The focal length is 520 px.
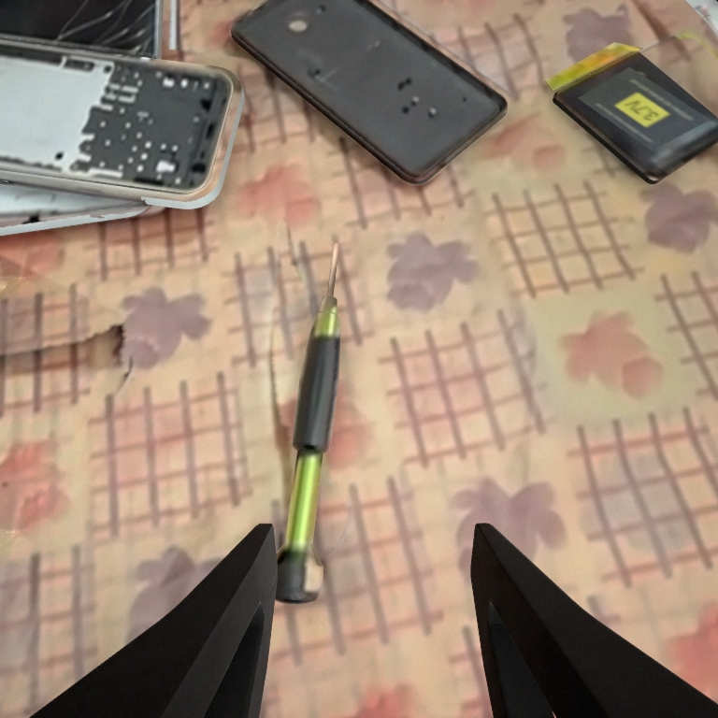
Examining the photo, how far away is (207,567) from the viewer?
17.4cm

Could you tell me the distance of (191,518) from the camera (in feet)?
0.588

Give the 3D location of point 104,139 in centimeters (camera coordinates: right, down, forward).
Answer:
(-10.9, -9.4, 22.2)

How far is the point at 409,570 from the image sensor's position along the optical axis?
0.564ft

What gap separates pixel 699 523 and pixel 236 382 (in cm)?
17.0

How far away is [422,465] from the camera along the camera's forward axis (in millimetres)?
184

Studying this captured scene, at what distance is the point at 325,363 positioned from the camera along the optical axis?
184 millimetres

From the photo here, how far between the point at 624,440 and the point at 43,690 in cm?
21.0

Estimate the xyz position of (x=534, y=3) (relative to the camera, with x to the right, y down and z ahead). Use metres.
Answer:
(0.089, -0.181, 0.262)

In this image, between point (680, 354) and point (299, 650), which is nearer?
point (299, 650)

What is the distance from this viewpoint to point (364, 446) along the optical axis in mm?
186

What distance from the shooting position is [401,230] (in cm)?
21.7

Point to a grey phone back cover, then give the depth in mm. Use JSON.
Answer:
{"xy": [410, 96], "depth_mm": 241}

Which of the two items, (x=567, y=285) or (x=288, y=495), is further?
(x=567, y=285)

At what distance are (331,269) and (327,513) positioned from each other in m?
0.093

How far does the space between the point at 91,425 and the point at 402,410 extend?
0.116 m

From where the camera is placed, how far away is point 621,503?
6.99 inches

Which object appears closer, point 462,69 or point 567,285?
point 567,285
